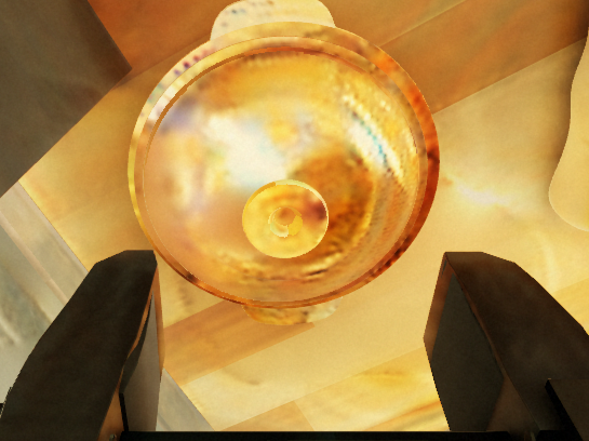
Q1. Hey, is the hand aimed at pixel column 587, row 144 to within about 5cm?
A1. no

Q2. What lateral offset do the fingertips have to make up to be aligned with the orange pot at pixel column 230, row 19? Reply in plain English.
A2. Just about 1.3cm left.

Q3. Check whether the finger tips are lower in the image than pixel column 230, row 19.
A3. Yes.

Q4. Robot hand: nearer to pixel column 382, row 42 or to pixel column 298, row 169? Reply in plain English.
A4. Pixel column 298, row 169 is the closer one.

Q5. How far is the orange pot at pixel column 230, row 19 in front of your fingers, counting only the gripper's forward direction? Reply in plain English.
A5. Roughly 6.3cm.

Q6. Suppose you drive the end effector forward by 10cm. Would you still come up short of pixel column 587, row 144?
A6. no

